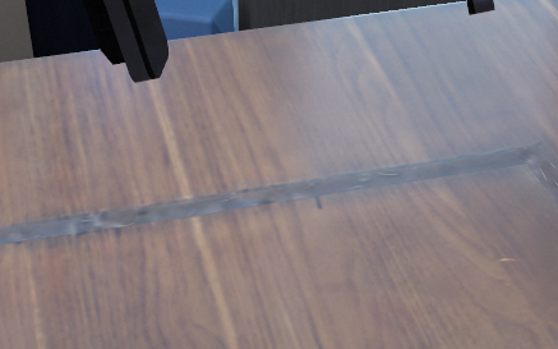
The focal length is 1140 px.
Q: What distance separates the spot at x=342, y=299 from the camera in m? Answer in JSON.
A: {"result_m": 0.682}
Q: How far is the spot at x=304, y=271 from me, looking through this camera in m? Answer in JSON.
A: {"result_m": 0.702}
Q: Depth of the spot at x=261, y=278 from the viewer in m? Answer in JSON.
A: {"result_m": 0.697}
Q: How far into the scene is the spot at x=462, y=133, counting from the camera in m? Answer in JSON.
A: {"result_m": 0.819}
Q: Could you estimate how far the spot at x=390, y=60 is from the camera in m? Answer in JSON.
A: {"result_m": 0.899}
